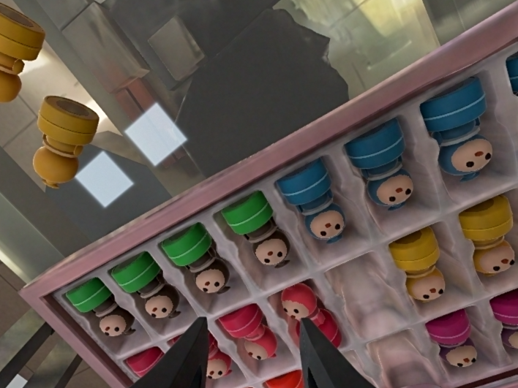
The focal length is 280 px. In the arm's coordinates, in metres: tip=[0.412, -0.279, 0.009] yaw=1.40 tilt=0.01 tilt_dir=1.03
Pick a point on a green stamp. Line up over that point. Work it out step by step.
Green stamp: at (214, 267)
Going straight down, the gripper lands at: (252, 254)
Error right in the picture ~ -0.019 m
Error up in the picture ~ 0.000 m
Picture right, in the arm's axes = (cos(yaw), sin(yaw)) = (cos(1.40), sin(1.40)) = (0.170, 0.985)
Picture up, in the arm's axes = (-sin(yaw), cos(yaw)) = (-0.985, 0.170)
Move = error right * picture right + error up * picture up = -0.019 * (0.170, 0.985) + 0.000 * (-0.985, 0.170) = (-0.003, -0.019) m
New position = tip + move = (0.412, -0.279) + (-0.003, -0.019) = (0.409, -0.298) m
Distance to move = sqrt((-0.003)**2 + (-0.019)**2) = 0.019 m
Lined up before moving (within 0.02 m)? 0.019 < 0.02, so yes
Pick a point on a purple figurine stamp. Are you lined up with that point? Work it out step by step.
Purple figurine stamp: at (455, 355)
Going straight down, the gripper lands at: (252, 254)
Error right in the picture ~ 0.106 m
Error up in the picture ~ -0.055 m
Picture right, in the arm's axes = (cos(yaw), sin(yaw)) = (cos(1.40), sin(1.40)) = (0.170, 0.985)
Picture up, in the arm's axes = (-sin(yaw), cos(yaw)) = (-0.985, 0.170)
Move = error right * picture right + error up * picture up = 0.106 * (0.170, 0.985) + (-0.055) * (-0.985, 0.170) = (0.072, 0.095) m
New position = tip + move = (0.412, -0.279) + (0.072, 0.095) = (0.484, -0.184) m
Distance to move = sqrt(0.072**2 + 0.095**2) = 0.119 m
Lined up (within 0.02 m)? 0.119 >= 0.02, so no
